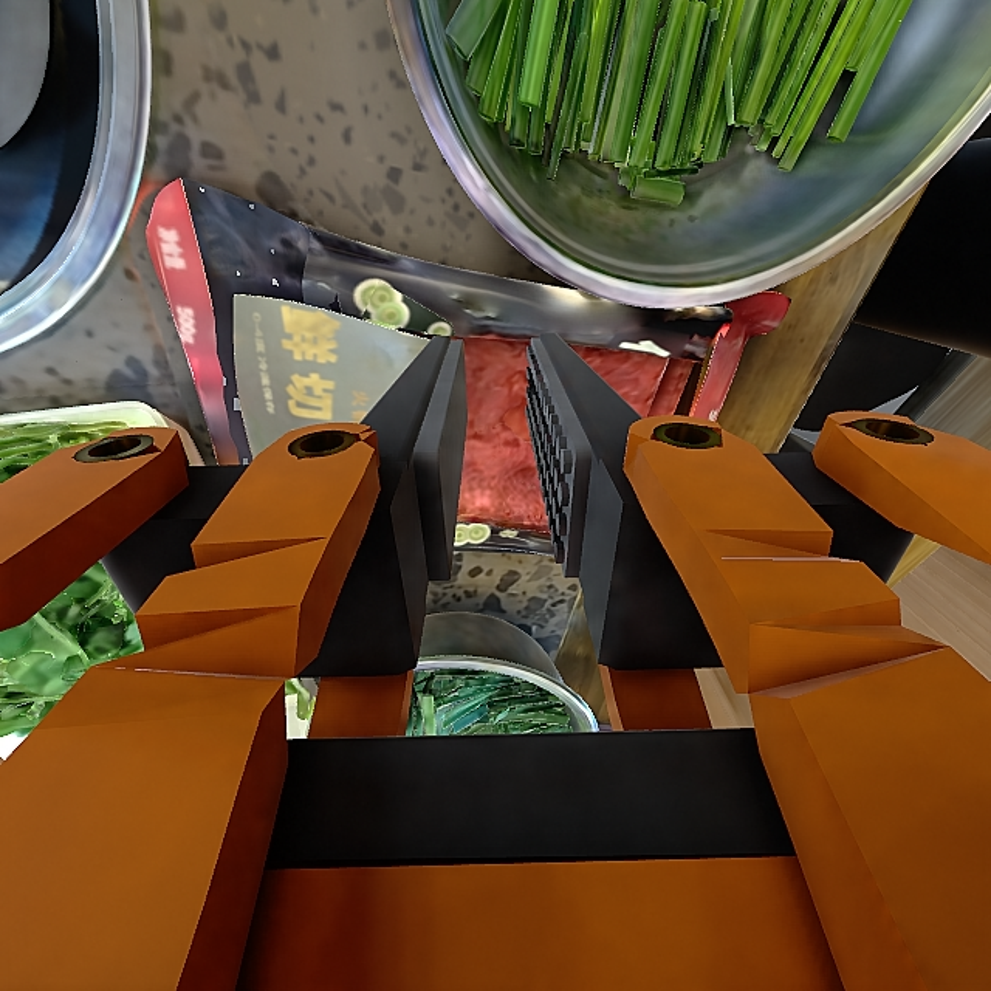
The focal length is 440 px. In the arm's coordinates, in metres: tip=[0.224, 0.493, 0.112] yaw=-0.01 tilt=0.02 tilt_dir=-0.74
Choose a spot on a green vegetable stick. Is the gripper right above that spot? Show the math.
Green vegetable stick: pixel (527, 79)
Going straight down, the gripper lands at: (489, 309)
Gap right in the picture ≈ 0.017 m
Gap up in the picture ≈ 0.079 m
Picture right, in the arm's axes = (cos(yaw), sin(yaw)) = (cos(-0.01), sin(-0.01)) = (1.000, -0.010)
Picture up, in the arm's axes = (-sin(yaw), cos(yaw)) = (0.010, 1.000)
Move = gap right × picture right + gap up × picture up = 0.017 × (1.000, -0.010) + 0.079 × (0.010, 1.000) = (0.018, 0.079) m
Target = tip + move = (0.224, 0.493) + (0.018, 0.079) = (0.242, 0.572) m
Length of the move = √(0.018² + 0.079²) = 0.081 m
Lined up (within 0.02 m)? 0.081 ≥ 0.02, so no
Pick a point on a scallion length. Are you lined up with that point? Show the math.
Scallion length: pixel (649, 6)
Going straight down, the gripper lands at: (489, 309)
Gap right in the picture ≈ 0.064 m
Gap up in the picture ≈ 0.101 m
Picture right, in the arm's axes = (cos(yaw), sin(yaw)) = (cos(-0.01), sin(-0.01)) = (1.000, -0.010)
Picture up, in the arm's axes = (-sin(yaw), cos(yaw)) = (0.010, 1.000)
Move = gap right × picture right + gap up × picture up = 0.064 × (1.000, -0.010) + 0.101 × (0.010, 1.000) = (0.065, 0.100) m
Target = tip + move = (0.224, 0.493) + (0.065, 0.100) = (0.289, 0.593) m
Length of the move = √(0.065² + 0.100²) = 0.119 m
Lined up (within 0.02 m)? 0.119 ≥ 0.02, so no
